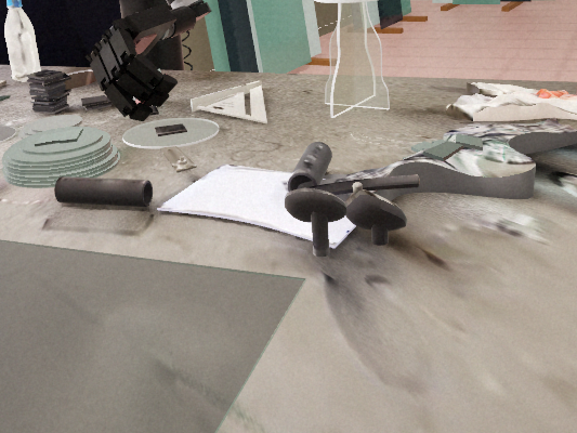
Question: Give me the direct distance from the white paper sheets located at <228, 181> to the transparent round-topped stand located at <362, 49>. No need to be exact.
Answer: The distance is about 0.42 metres.

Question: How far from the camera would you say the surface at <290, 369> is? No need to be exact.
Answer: Close to 0.64 metres.

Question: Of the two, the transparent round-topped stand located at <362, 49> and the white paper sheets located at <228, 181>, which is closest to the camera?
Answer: The white paper sheets, by the look of it.

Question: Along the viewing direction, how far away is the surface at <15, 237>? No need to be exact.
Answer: It's about 0.90 metres away.

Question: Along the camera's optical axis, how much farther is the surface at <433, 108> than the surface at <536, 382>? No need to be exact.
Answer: About 0.70 metres.

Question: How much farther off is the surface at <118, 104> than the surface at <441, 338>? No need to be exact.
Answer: 0.54 metres more distance.

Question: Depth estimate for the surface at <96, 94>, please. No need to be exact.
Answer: 1.57 metres, roughly.

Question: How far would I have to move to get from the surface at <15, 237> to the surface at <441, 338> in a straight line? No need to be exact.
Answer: About 0.54 metres.

